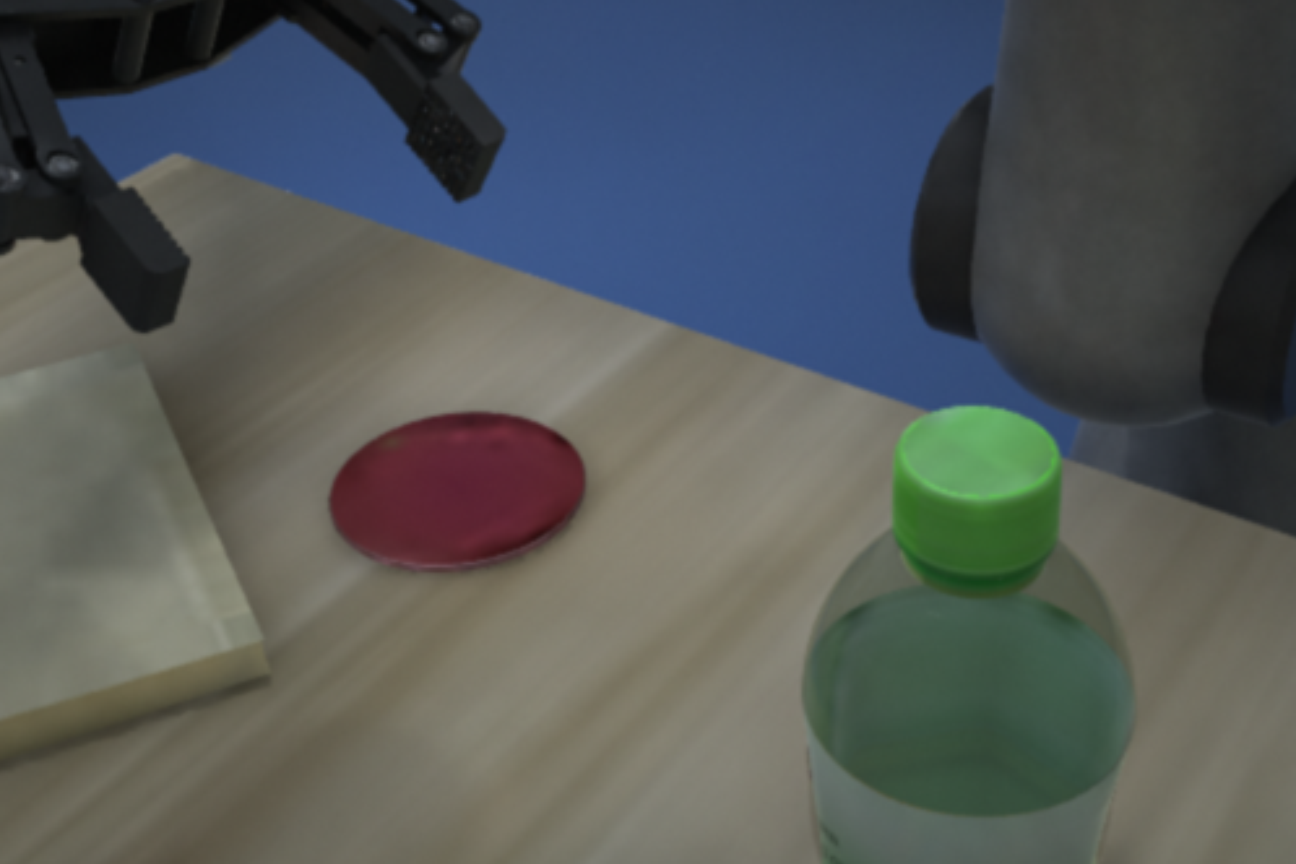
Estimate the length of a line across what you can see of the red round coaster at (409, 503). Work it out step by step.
Physical size ≈ 9.0 cm
Opposite edges: (331, 491), (585, 491)
Apparent size = 585 - 331 = 254 px
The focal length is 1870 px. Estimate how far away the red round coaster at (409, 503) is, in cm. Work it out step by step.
Distance from the camera = focal length × physical size / apparent size = 1870 × 9.0 / 254 = 66.3 cm
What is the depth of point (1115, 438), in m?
0.975
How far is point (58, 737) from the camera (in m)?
0.562
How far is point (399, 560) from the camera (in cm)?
62.7
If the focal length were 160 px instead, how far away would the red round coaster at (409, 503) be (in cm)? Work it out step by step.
Distance from the camera = focal length × physical size / apparent size = 160 × 9.0 / 254 = 5.7 cm
